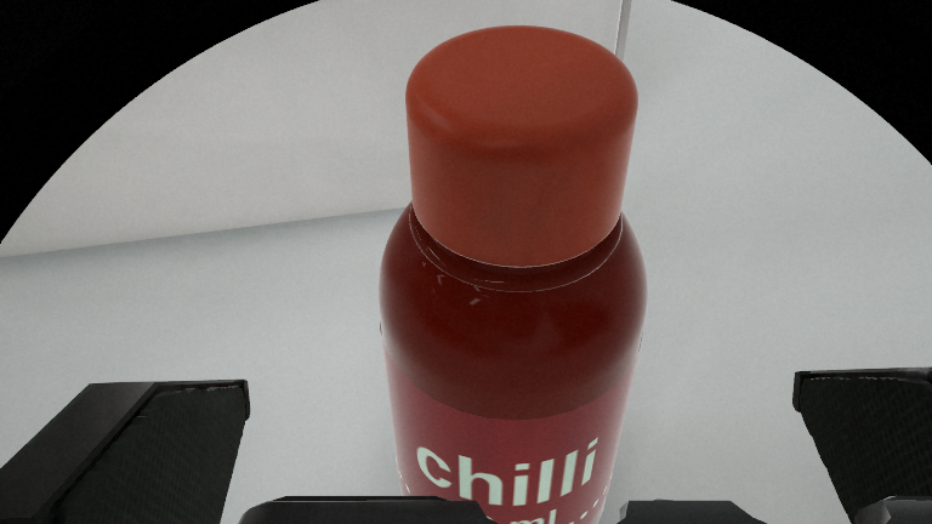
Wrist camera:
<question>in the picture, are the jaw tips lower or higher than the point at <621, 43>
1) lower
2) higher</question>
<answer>1</answer>
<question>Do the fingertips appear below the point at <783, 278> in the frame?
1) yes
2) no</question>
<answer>1</answer>
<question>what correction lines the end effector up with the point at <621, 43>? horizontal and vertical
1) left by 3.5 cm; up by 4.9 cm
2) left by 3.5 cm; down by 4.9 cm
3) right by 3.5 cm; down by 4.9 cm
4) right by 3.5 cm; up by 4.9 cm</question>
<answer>4</answer>
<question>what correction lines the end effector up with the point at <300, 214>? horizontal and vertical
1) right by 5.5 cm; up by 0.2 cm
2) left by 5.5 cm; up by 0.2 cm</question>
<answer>2</answer>
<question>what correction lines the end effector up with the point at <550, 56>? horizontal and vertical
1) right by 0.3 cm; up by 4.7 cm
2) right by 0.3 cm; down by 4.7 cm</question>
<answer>1</answer>
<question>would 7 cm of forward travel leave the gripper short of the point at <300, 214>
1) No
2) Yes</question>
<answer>2</answer>
